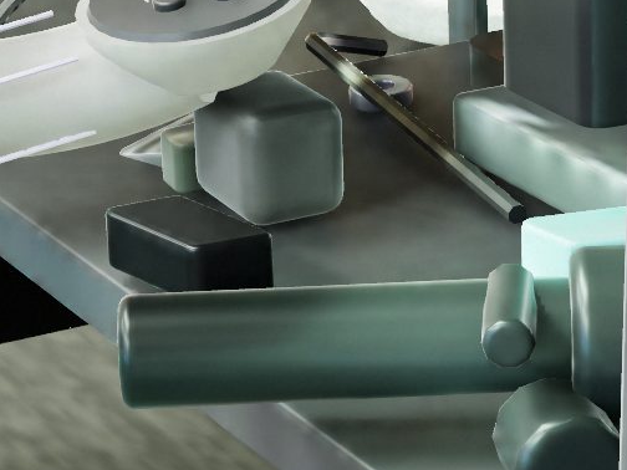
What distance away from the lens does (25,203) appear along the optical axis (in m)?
0.870

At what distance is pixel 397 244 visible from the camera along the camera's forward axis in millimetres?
831

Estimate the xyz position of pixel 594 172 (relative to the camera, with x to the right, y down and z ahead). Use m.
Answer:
(0.073, -0.016, 0.811)

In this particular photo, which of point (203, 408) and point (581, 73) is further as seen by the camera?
point (581, 73)

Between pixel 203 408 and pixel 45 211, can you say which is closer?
pixel 203 408

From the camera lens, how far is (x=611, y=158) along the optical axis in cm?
81.5

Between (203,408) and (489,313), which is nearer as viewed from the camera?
(489,313)

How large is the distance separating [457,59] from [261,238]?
0.690 ft

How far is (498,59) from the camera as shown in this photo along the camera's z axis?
934mm

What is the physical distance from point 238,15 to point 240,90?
4.3 centimetres

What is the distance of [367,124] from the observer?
36.29 inches

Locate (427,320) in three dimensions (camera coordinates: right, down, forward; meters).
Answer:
(0.025, 0.019, 0.699)

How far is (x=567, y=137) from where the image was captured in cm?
83.3

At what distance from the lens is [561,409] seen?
684 millimetres

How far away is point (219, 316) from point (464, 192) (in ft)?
0.585

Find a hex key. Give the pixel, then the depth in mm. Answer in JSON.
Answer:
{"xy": [404, 121], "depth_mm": 897}

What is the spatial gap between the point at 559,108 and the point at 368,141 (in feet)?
0.252

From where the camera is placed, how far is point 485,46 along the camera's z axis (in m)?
0.945
